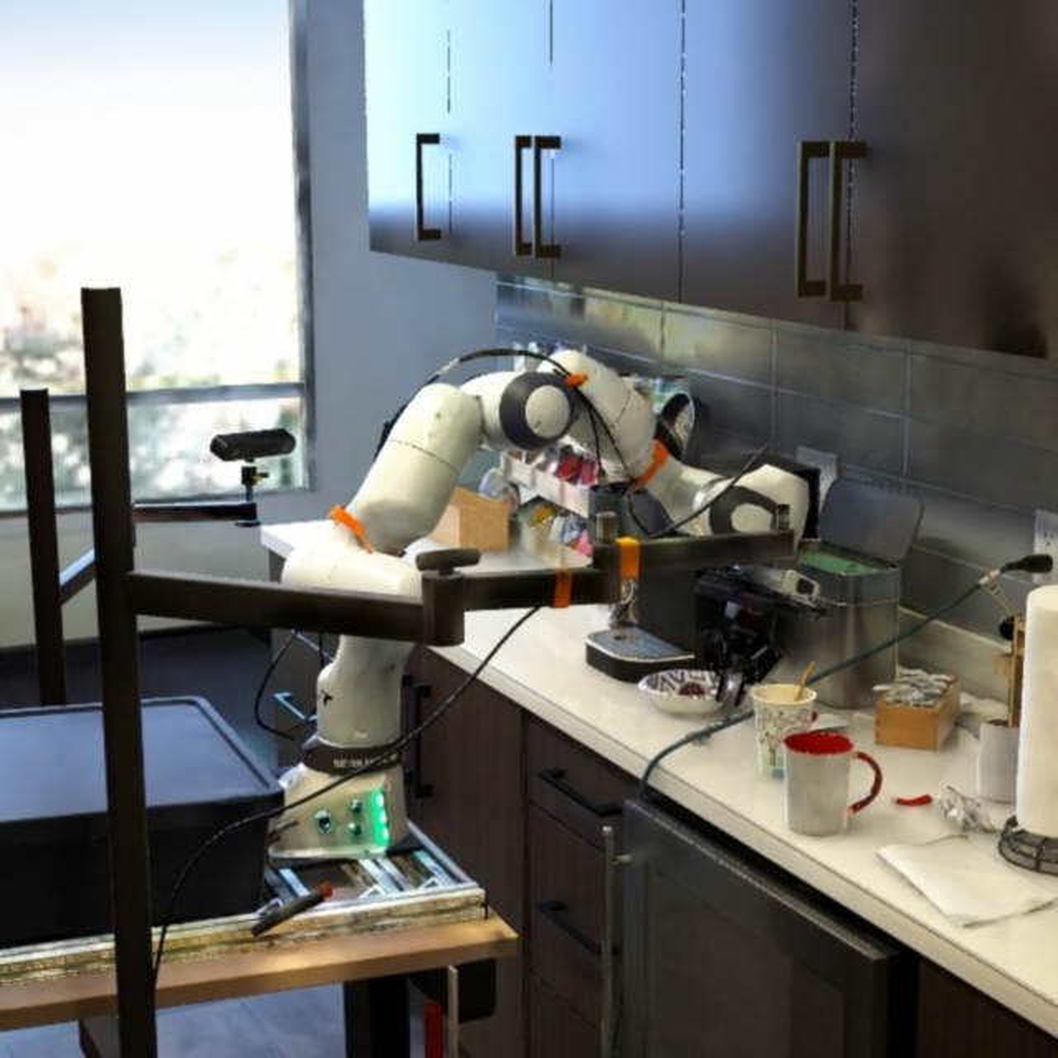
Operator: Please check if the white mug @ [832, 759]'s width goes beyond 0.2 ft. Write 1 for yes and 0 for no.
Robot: 1
